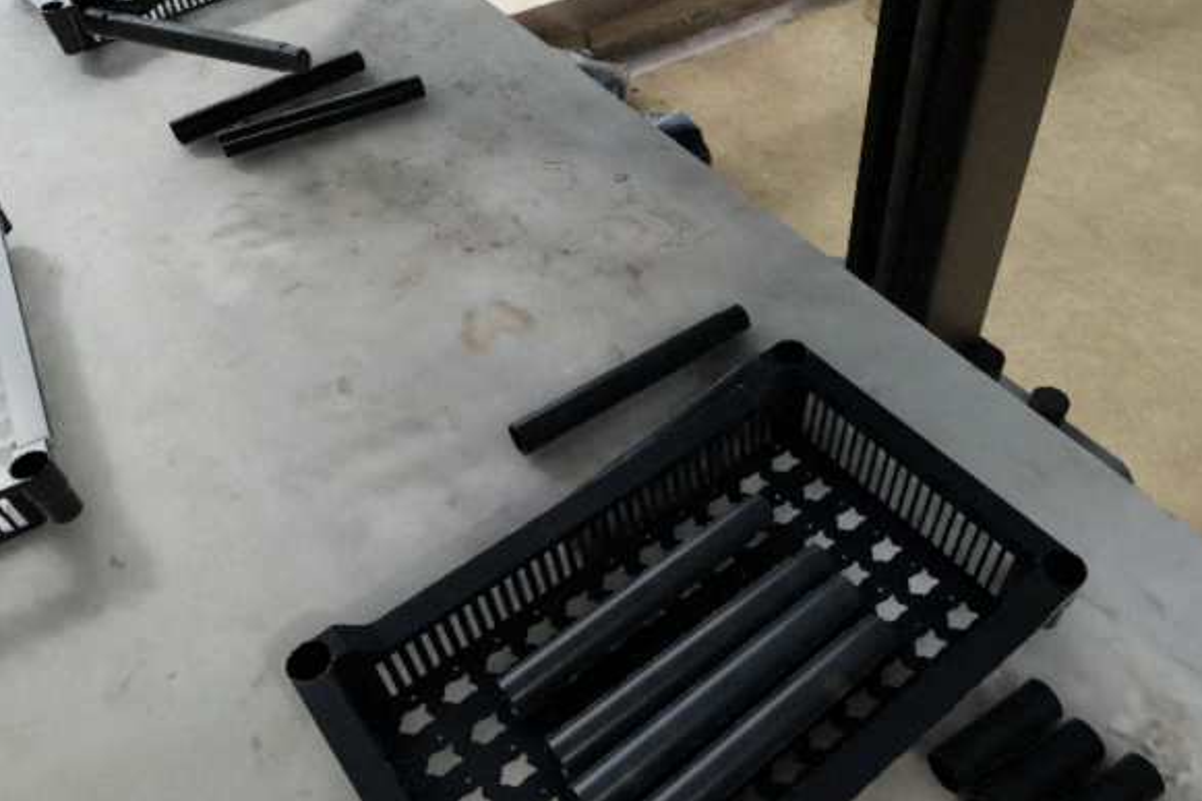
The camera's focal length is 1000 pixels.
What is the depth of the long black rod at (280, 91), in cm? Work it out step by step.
True size ≈ 13.9 cm
Opposite edges: (174, 134), (363, 58)
Size in the image = √((363 − 174)² + (134 − 58)²) = 204 px
Depth = focal length × true size / size in the image = 1000 × 13.9 / 204 = 68.1 cm
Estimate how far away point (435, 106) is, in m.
0.690
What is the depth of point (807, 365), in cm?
45.4
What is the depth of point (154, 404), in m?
0.512
